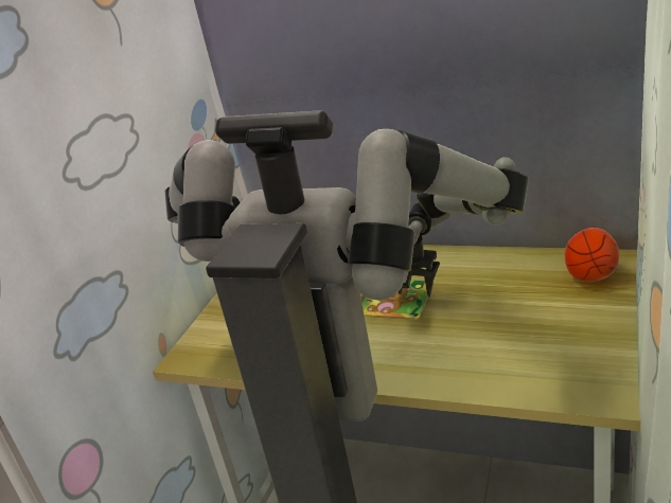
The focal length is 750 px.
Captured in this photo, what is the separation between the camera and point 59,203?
4.504ft

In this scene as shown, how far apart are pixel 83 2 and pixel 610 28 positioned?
3.426 ft

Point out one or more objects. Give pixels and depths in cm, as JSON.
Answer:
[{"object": "teddy bear puzzle board", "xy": [381, 313], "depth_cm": 169.3}, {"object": "small basketball", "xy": [581, 263], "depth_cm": 161.5}]

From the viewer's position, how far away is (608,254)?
1.601 meters

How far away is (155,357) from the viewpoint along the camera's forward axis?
1664 mm

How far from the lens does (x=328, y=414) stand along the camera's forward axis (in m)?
1.199

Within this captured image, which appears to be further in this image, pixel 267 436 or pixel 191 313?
pixel 191 313

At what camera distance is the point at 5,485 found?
8.216 ft

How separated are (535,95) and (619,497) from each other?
45.20 inches

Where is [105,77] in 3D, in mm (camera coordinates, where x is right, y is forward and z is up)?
(-456, 1481, 344)

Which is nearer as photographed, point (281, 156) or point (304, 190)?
point (281, 156)

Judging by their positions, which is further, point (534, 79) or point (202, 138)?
point (202, 138)

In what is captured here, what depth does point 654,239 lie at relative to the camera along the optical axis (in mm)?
1097

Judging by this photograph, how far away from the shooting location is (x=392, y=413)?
2297 millimetres

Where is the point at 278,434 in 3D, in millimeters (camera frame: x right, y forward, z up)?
(-90, 1171, -287)

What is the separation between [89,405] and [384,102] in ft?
3.081

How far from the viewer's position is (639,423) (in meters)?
1.294

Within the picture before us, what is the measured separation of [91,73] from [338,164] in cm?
67.4
